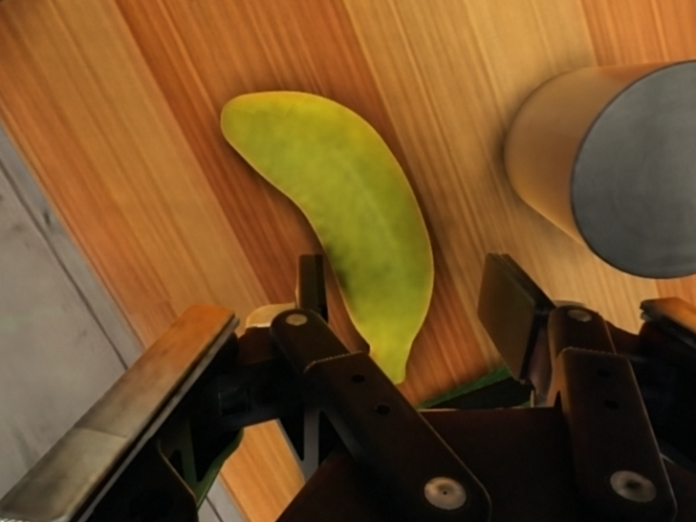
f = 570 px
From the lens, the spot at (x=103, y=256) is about 189 millimetres away.
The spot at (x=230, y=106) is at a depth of 159 millimetres.
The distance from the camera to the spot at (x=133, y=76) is 172 millimetres.
